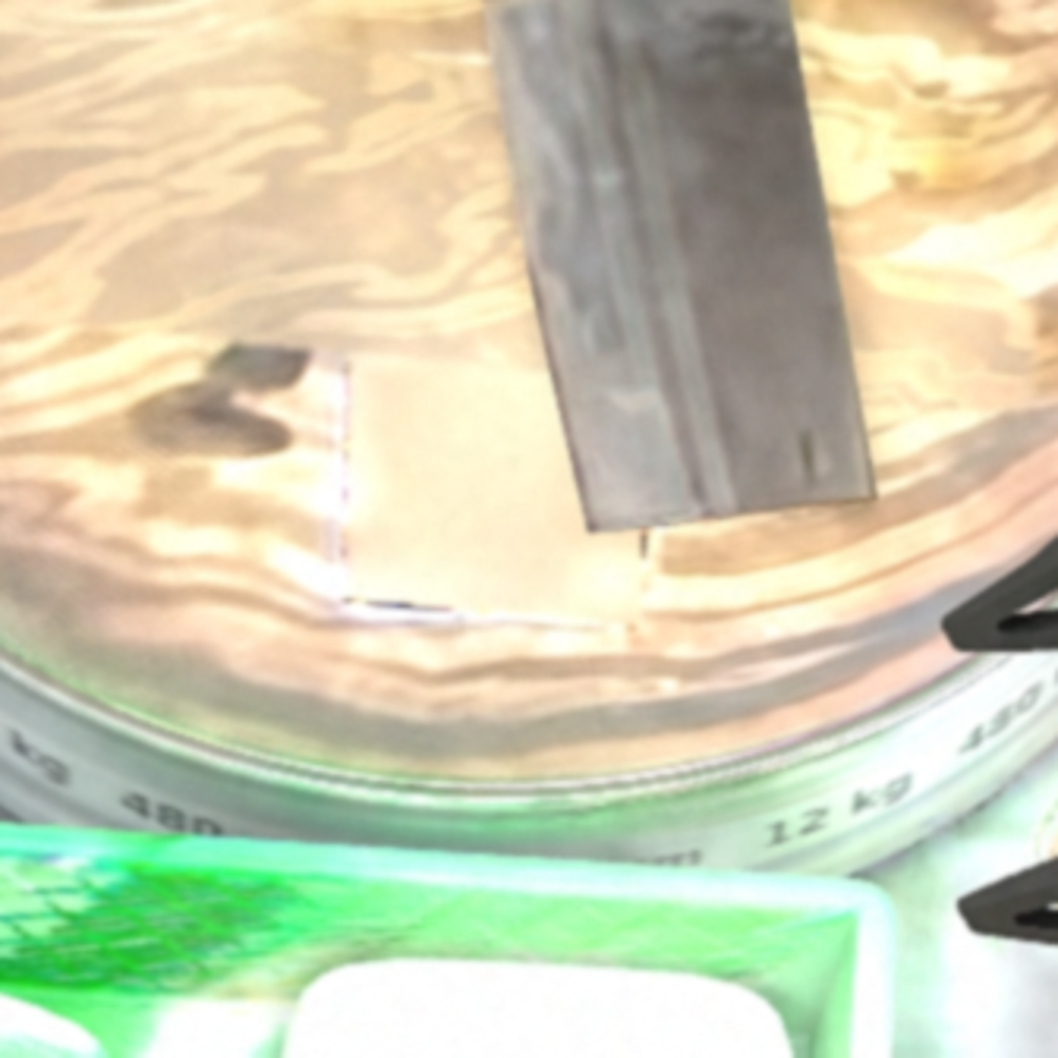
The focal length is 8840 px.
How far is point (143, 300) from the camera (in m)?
2.686
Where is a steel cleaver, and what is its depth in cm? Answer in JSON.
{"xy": [700, 212], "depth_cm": 270.4}
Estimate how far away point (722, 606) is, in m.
2.621
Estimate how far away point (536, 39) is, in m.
2.746
